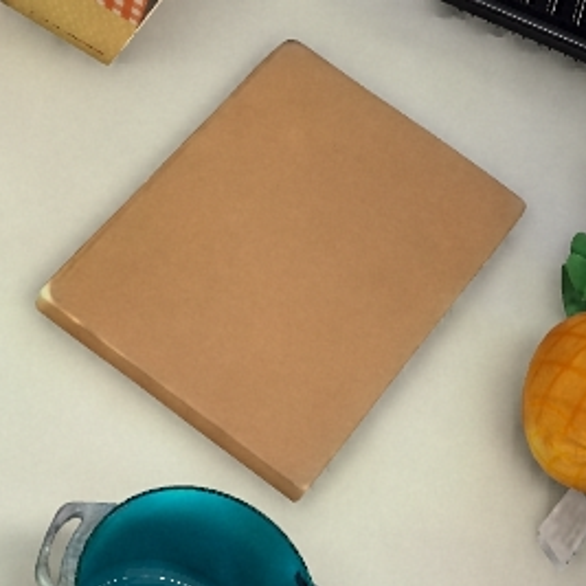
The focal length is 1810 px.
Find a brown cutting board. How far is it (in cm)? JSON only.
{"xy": [303, 260], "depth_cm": 99.3}
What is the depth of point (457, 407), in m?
0.990
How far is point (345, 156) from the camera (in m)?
1.032
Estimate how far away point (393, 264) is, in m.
1.004
